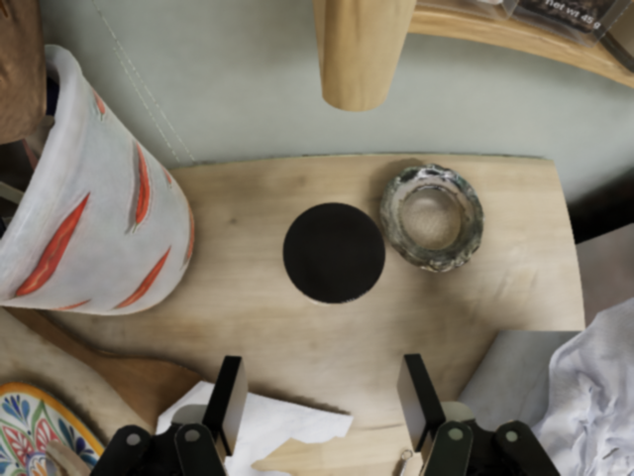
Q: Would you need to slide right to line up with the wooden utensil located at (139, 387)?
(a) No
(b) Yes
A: (a)
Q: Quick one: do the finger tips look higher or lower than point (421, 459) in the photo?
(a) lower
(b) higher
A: (b)
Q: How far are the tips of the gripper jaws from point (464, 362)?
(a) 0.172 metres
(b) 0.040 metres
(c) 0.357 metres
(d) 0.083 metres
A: (a)
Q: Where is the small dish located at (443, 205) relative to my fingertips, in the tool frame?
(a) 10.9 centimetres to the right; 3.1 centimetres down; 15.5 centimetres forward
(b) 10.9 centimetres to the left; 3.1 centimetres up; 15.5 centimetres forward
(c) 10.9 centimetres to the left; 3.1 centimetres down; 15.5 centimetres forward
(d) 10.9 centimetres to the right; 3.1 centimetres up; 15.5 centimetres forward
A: (d)
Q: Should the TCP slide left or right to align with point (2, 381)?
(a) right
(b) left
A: (b)
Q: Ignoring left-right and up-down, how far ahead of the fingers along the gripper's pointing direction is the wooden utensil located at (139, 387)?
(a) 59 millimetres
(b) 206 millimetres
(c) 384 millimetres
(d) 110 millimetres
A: (a)
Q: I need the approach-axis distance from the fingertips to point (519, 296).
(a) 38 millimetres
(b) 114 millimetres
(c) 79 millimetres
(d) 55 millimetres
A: (b)
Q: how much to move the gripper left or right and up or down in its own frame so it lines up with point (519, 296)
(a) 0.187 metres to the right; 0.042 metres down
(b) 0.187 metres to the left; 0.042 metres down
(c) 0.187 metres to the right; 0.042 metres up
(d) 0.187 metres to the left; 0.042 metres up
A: (a)
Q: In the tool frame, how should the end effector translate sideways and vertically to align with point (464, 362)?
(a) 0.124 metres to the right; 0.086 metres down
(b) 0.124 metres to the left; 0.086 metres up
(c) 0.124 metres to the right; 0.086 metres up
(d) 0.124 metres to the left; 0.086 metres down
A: (a)
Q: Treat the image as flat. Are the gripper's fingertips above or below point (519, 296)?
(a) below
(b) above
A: (a)
